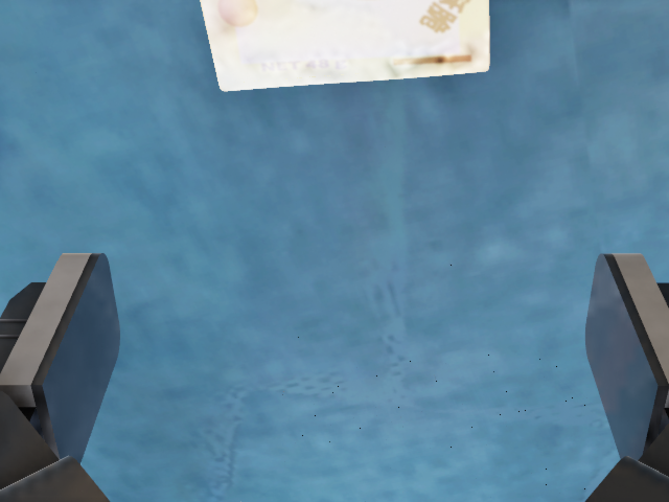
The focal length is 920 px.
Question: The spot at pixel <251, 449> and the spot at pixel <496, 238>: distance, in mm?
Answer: 152 mm

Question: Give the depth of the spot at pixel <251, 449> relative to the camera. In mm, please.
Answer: 405 mm

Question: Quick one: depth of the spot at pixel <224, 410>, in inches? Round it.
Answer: 15 in

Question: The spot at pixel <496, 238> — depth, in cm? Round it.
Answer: 33 cm

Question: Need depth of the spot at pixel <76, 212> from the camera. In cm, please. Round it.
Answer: 32 cm

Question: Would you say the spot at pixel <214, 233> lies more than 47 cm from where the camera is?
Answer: nope

